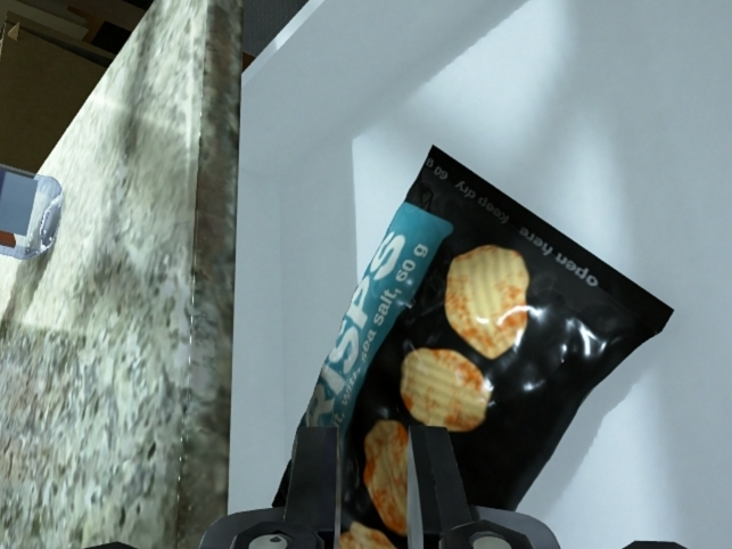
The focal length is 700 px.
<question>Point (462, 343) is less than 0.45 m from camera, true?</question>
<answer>yes</answer>
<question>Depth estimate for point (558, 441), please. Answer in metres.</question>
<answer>0.284 m</answer>
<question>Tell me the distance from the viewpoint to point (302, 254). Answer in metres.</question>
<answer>0.503 m</answer>
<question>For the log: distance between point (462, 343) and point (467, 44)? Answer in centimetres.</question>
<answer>19.5 cm</answer>
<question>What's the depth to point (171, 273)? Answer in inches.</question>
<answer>13.5 in</answer>
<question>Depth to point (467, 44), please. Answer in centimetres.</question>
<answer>41.1 cm</answer>
